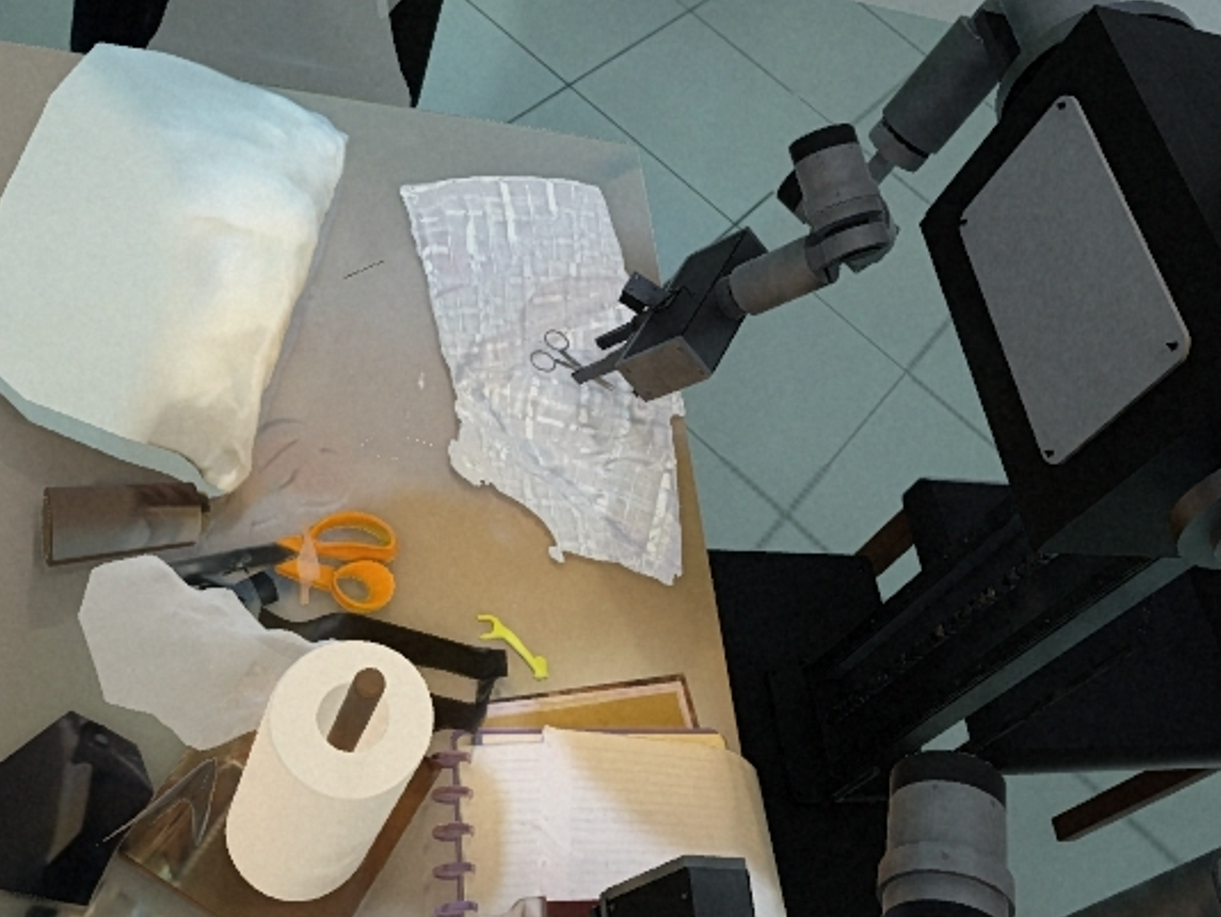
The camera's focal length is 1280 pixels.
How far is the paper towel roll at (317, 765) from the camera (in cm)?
74.7
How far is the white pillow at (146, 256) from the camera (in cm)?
102.2
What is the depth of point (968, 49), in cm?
113.4
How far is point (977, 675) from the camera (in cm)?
128.3
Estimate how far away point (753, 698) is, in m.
1.59
